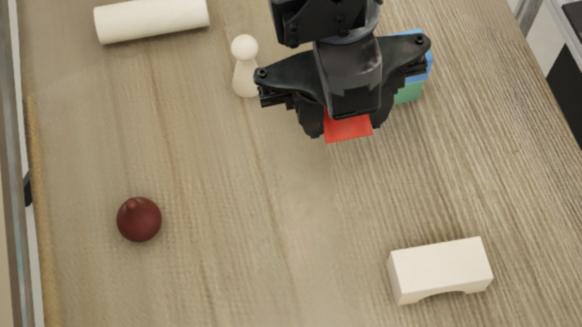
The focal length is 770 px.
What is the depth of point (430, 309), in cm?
51.5
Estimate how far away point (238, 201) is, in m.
0.56
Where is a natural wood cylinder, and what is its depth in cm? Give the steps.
Position in the image: (161, 13)
Endpoints: (95, 26), (207, 6)
Apparent size = sqrt((207 - 95)^2 + (26 - 6)^2) = 114 px
Real size ≈ 9.0 cm
Depth = focal length * real size / apparent size = 770 * 9.0 / 114 = 60.8 cm
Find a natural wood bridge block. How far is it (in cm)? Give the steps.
Position in the image: (438, 276)
Endpoints: (389, 279), (488, 262)
Apparent size = sqrt((488 - 389)^2 + (279 - 262)^2) = 100 px
Real size ≈ 6.5 cm
Depth = focal length * real size / apparent size = 770 * 6.5 / 100 = 50.0 cm
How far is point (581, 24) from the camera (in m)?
0.61
